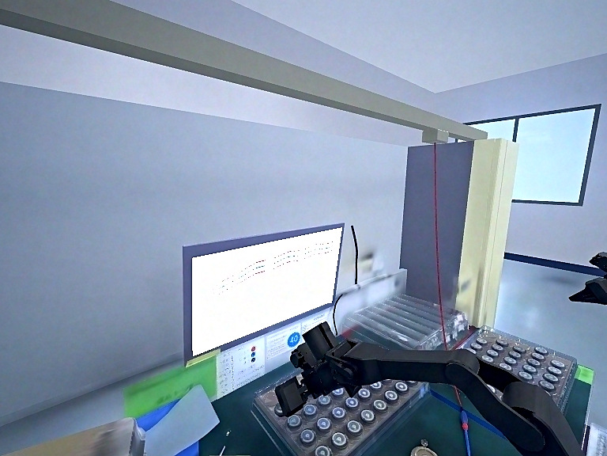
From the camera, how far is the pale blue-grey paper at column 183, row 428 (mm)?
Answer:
Approximately 583 millimeters.
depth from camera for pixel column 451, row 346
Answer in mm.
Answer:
Approximately 981 millimeters.
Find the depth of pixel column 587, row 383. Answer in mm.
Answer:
Approximately 816 millimeters.
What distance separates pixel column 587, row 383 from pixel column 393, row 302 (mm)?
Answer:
Approximately 608 millimeters.
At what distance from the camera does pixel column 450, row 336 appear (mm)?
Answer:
Approximately 981 millimeters.
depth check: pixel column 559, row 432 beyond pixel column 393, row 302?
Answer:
No.
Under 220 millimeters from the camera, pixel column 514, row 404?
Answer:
No.
